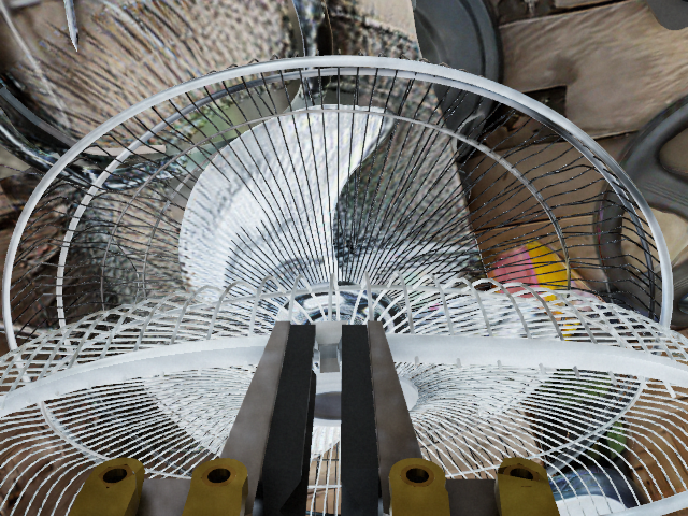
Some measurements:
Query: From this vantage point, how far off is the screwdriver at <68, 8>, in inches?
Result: 17.2
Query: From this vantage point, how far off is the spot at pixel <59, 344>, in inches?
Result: 9.1
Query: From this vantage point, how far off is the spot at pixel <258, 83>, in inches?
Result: 14.5
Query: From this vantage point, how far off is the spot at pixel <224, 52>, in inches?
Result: 18.1
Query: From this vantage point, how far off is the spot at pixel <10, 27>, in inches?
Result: 18.0
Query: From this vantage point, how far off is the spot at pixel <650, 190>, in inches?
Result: 42.4
